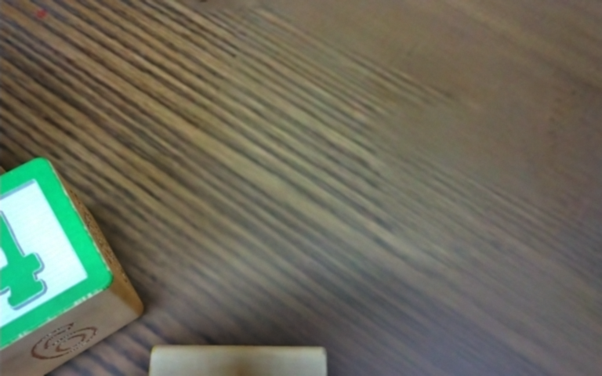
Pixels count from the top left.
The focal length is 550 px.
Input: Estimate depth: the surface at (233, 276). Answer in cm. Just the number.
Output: 12.8
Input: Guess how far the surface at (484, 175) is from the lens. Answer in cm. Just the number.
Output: 14.4
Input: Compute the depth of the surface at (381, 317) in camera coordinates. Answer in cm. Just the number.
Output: 12.7
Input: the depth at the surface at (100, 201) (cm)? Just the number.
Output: 13.3
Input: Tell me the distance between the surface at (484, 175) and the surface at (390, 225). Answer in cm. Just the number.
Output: 3.0
